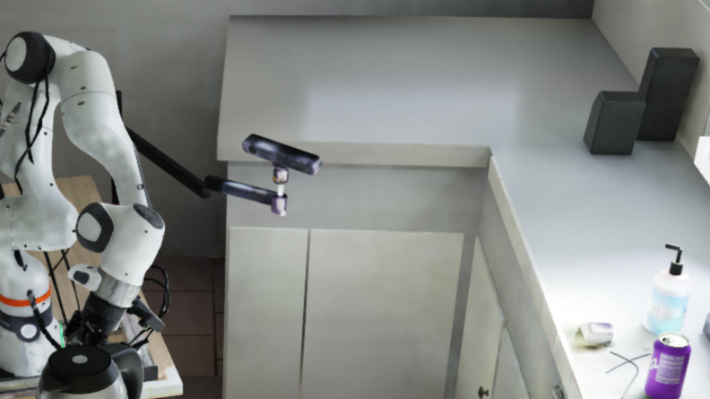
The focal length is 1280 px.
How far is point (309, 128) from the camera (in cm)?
355.8
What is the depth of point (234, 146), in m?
3.498
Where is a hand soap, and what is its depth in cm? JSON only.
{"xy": [675, 298], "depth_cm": 253.5}
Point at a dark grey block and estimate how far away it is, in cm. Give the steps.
Position in the image: (678, 78)
Edges: (649, 140), (677, 47)
Apparent size = sqrt((677 - 649)^2 + (140 - 47)^2) = 97 px
True size: about 26.0 cm
Distance = focal length * true size / apparent size = 1280 * 26.0 / 97 = 343.1 cm
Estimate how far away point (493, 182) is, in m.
3.337
